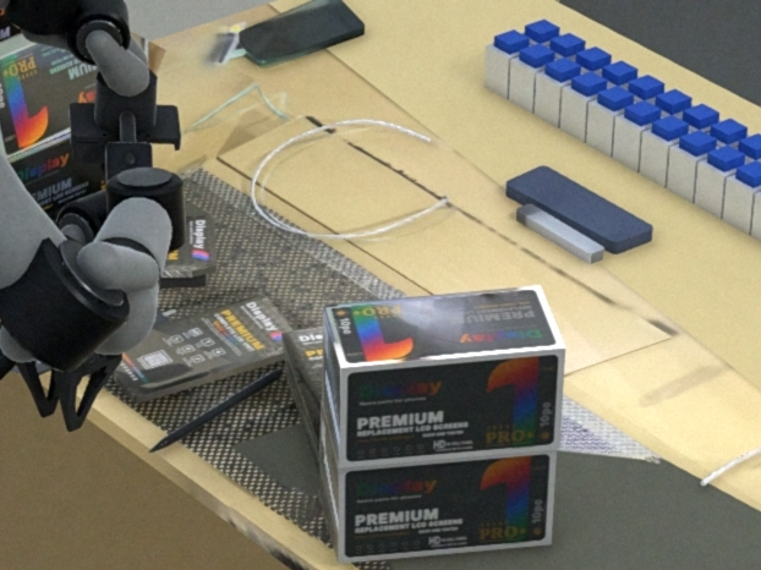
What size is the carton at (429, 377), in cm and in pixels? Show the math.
Real size ≈ 20.7 cm
Edge pixels: (321, 387), (563, 366)
Size in pixels = √((563 − 321)² + (387 − 366)²) = 243 px
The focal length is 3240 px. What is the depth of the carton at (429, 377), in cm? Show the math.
Depth = focal length × real size / size in pixels = 3240 × 20.7 / 243 = 276.0 cm
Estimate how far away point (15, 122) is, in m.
3.135
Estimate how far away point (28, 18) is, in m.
2.926
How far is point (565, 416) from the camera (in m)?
2.977
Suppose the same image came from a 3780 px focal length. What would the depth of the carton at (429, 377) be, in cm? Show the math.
Depth = focal length × real size / size in pixels = 3780 × 20.7 / 243 = 322.0 cm
